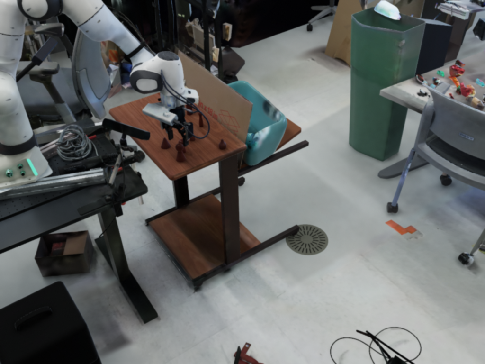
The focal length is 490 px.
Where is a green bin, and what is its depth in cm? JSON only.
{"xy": [380, 65], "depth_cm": 267.3}
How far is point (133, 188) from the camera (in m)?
1.789
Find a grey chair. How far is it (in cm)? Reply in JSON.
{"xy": [452, 149], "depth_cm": 238.3}
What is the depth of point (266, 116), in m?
2.194
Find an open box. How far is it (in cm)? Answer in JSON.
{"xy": [75, 245], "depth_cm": 240.5}
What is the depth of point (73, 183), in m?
1.774
